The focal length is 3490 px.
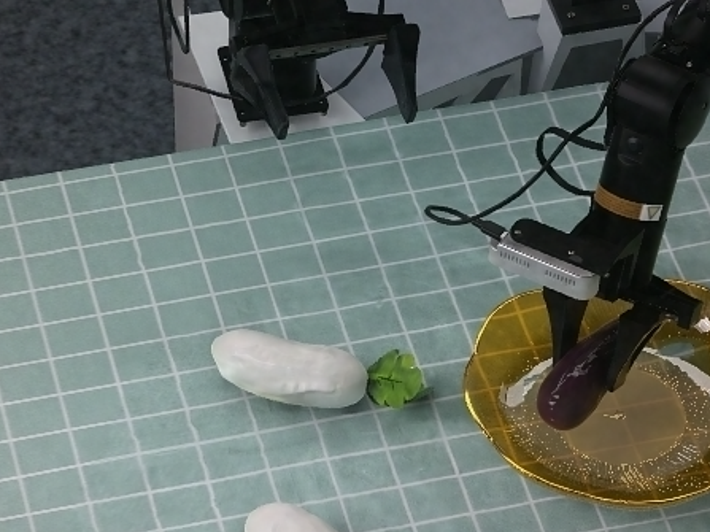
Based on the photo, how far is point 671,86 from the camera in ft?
8.57

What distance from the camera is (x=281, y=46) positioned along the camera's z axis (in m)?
2.81

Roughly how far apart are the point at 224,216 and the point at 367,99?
0.20 meters

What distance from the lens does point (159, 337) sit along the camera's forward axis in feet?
9.24

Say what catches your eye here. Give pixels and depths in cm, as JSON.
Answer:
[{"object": "white radish", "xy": [235, 361], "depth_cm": 274.2}]

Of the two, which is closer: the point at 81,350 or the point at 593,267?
the point at 593,267

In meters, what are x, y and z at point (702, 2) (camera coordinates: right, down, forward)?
(0.262, -0.198, 2.631)

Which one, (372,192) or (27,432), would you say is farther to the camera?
(372,192)

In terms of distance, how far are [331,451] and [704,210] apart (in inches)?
16.35

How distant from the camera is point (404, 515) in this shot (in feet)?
8.82

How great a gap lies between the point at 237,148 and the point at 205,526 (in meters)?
0.42

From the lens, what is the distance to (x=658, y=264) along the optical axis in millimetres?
2881

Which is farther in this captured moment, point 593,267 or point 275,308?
point 275,308

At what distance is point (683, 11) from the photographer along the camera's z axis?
8.760 ft

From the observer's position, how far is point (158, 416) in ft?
9.04

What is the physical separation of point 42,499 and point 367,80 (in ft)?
1.82

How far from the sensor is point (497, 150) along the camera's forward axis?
2976mm

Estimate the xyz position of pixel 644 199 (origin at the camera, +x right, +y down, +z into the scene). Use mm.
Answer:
(218, -50, 2641)
